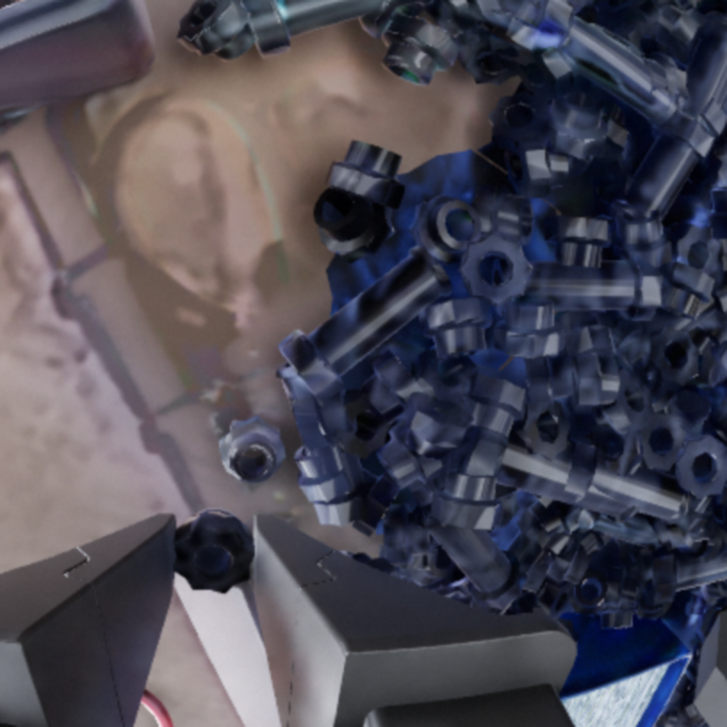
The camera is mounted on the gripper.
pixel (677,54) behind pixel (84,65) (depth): 3 cm
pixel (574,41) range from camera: 12 cm
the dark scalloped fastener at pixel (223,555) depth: 12 cm
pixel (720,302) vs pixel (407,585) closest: pixel (407,585)
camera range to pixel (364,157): 12 cm
